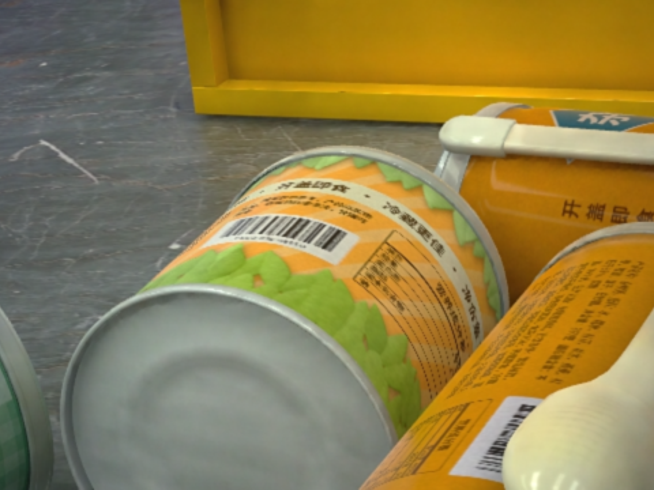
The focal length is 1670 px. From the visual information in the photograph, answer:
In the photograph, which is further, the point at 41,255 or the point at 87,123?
the point at 87,123

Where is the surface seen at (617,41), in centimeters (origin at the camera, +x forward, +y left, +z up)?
(62.4, -10.9, 7.6)

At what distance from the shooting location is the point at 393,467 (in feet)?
0.915

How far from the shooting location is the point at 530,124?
1.439 ft

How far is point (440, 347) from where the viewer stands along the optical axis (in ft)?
1.189

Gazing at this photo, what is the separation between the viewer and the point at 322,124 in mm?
675

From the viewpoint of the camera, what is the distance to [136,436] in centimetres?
35.5

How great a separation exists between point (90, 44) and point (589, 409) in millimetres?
612

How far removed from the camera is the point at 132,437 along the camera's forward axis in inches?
14.00

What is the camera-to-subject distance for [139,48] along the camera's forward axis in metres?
0.819

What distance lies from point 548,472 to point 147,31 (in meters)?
0.631

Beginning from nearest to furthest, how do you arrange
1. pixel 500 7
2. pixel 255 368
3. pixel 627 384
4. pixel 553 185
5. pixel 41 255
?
1. pixel 627 384
2. pixel 255 368
3. pixel 553 185
4. pixel 41 255
5. pixel 500 7

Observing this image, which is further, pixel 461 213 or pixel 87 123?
pixel 87 123

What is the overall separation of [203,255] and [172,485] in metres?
0.050

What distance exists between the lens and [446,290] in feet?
1.224

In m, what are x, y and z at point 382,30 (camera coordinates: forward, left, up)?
(0.663, -0.022, 0.085)

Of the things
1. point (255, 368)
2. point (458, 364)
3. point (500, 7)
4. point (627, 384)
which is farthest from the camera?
point (500, 7)

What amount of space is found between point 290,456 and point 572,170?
0.122 meters

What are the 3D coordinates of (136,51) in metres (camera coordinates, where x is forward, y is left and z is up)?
(0.815, 0.093, 0.095)

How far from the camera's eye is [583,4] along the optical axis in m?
0.624

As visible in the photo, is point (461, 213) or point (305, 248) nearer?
point (305, 248)
